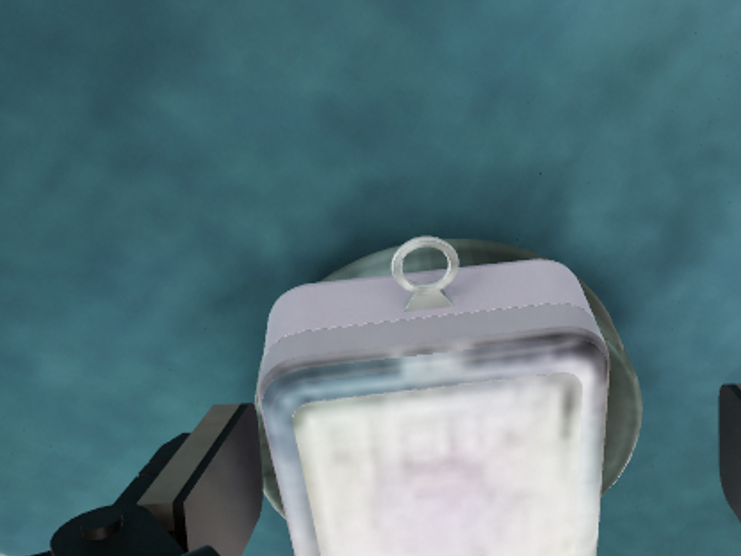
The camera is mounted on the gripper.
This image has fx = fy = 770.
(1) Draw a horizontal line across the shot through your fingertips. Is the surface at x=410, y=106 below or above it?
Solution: above
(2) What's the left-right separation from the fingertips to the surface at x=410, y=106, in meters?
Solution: left by 0.015 meters
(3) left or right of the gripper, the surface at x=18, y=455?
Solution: left
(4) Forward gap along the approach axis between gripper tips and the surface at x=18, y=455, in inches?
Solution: 1.2 inches
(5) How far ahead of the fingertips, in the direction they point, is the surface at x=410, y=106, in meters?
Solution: 0.010 meters
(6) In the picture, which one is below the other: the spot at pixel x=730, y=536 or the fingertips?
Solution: the spot at pixel x=730, y=536
